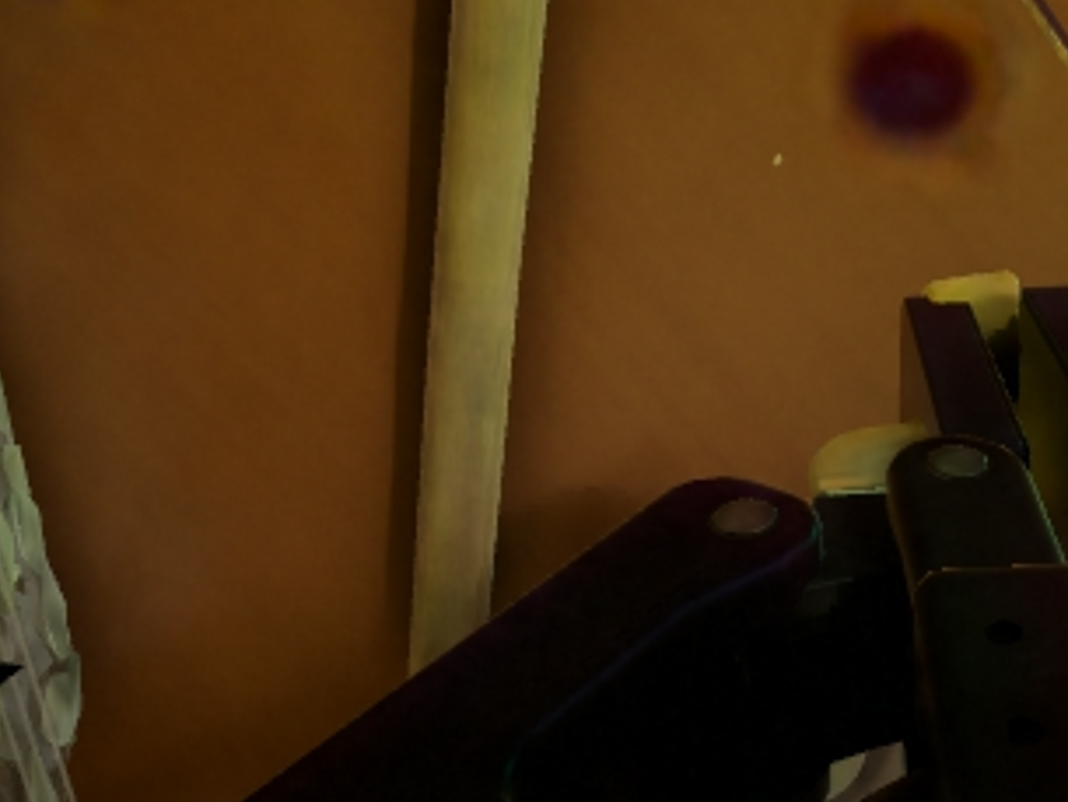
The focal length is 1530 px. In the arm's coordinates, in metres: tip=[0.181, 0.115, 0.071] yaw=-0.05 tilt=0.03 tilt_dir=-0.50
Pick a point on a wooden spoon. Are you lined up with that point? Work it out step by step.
Wooden spoon: at (442, 590)
Going straight down, the gripper lands at: (897, 181)
Offset right in the image ≈ -0.073 m
Offset up in the image ≈ -0.057 m
Image right, in the arm's axes = (cos(yaw), sin(yaw)) = (cos(-0.05), sin(-0.05)) = (0.999, -0.050)
Image up, in the arm's axes = (-sin(yaw), cos(yaw)) = (0.050, 0.999)
Move = offset right × image right + offset up × image up = -0.073 × (0.999, -0.050) + (-0.057) × (0.050, 0.999) = (-0.076, -0.053) m
Goal = tip + move = (0.181, 0.115) + (-0.076, -0.053) = (0.105, 0.062) m
Distance to move = √((-0.076)² + (-0.053)²) = 0.093 m
Lined up (within 0.02 m)? 0.093 ≥ 0.02, so no
